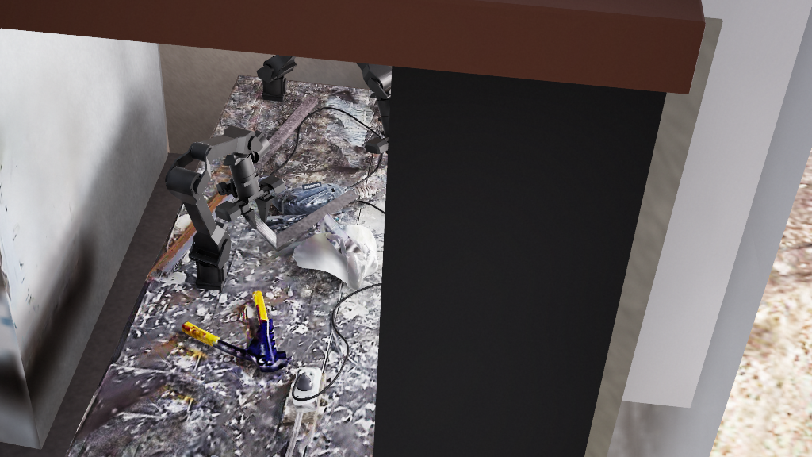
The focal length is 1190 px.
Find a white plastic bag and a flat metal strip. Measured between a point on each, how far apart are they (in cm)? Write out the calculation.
White plastic bag: at (352, 272), depth ~ 289.1 cm
Flat metal strip: at (272, 238), depth ~ 298.1 cm
Offset in the image plane ~ 22.1 cm
Depth offset = 298.1 - 289.1 = 9.0 cm
Total distance = sqrt(offset in the image plane**2 + depth offset**2) = sqrt(22.1**2 + 9.0**2) = 23.9 cm
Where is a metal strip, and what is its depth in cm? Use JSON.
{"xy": [273, 140], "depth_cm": 338.5}
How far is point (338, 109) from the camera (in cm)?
354.5
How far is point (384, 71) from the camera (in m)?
3.207
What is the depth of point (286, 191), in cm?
313.9
